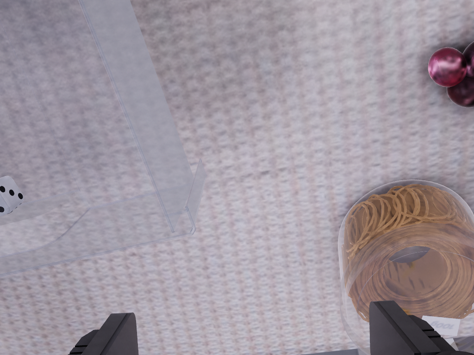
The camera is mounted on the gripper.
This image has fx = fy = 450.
Is the gripper's aim off the surface at x=355, y=118 by no more than 2 inches? (yes/no) no
Is the surface at x=407, y=16 still farther away than 11 inches along the line the tool tip is pointing? (yes/no) no
up or down in the cam view to aim at the surface at x=407, y=16 Up, in its own frame.
